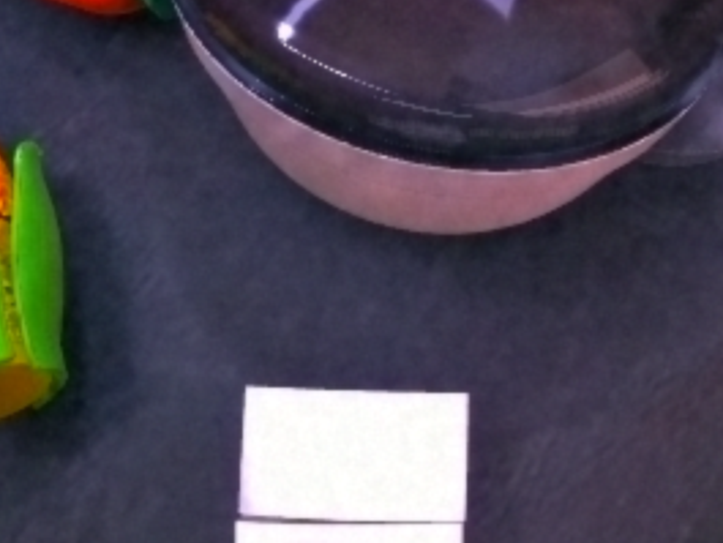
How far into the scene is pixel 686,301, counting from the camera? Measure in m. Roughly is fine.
0.15
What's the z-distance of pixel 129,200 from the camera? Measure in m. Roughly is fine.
0.15
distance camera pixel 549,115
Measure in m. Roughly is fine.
0.09
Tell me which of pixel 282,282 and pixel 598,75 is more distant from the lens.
pixel 282,282
